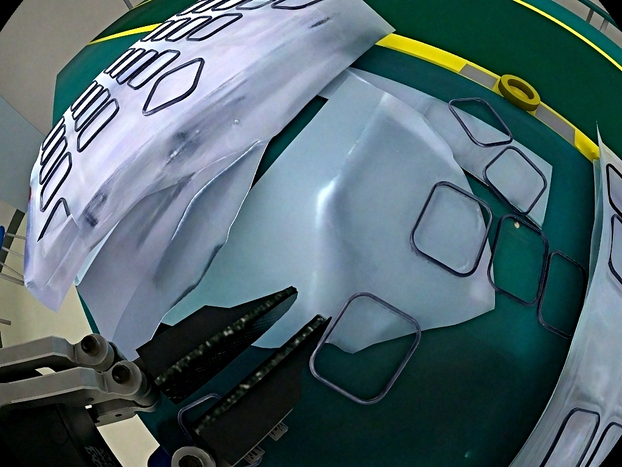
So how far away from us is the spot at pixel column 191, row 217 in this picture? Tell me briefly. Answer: About 12.0 centimetres from the camera.
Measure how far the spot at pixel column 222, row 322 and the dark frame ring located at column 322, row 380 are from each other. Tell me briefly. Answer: Close to 5.4 centimetres.
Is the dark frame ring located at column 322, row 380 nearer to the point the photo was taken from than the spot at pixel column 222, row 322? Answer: No.
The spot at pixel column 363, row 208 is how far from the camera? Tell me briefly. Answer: It's 12.2 centimetres away.
